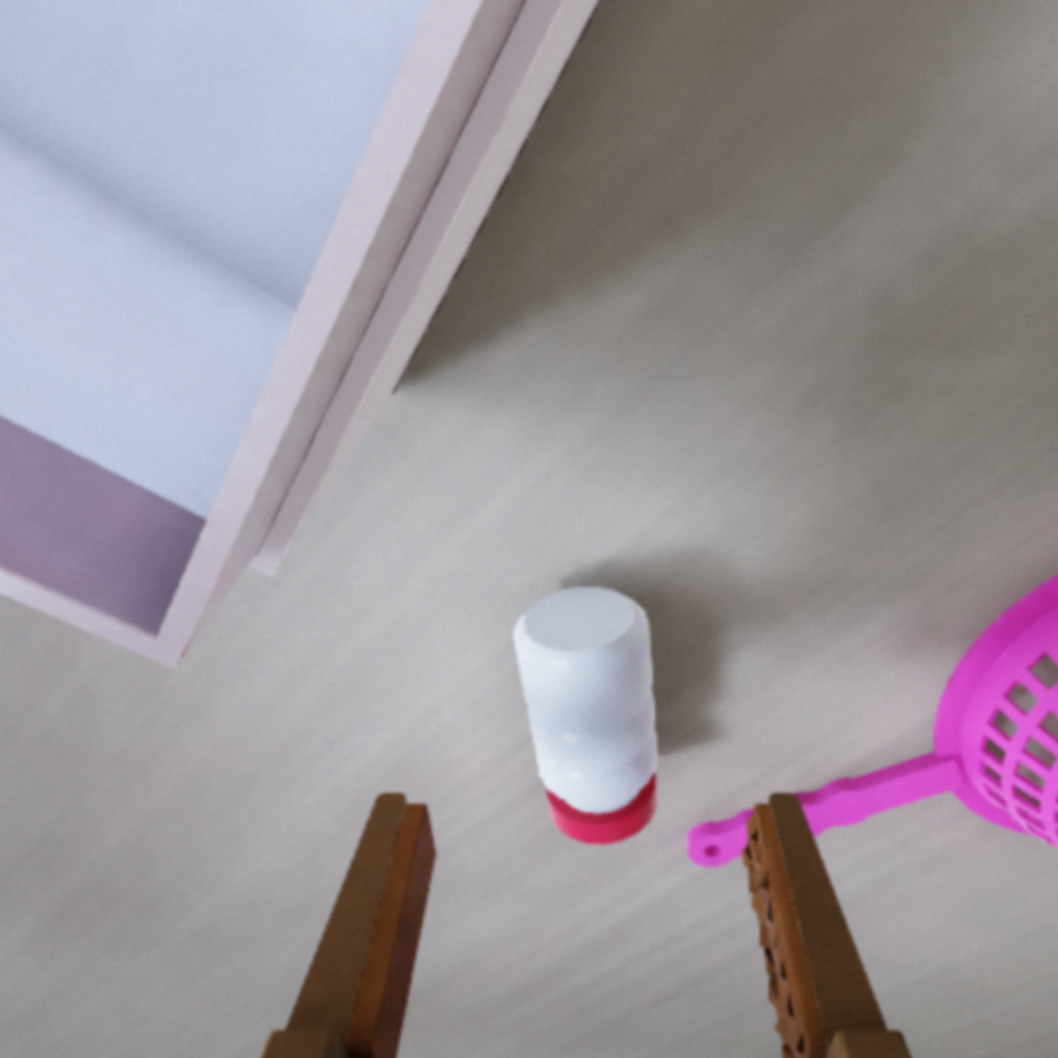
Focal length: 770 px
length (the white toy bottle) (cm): 4.7
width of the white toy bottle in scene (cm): 2.1
